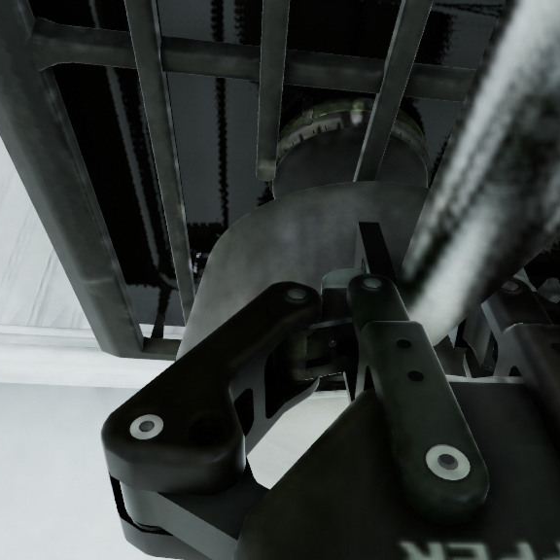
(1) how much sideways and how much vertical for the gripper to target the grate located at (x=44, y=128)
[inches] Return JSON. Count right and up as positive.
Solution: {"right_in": -6.0, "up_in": 0.7}
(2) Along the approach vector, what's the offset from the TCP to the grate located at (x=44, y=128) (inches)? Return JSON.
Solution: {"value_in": 3.4}
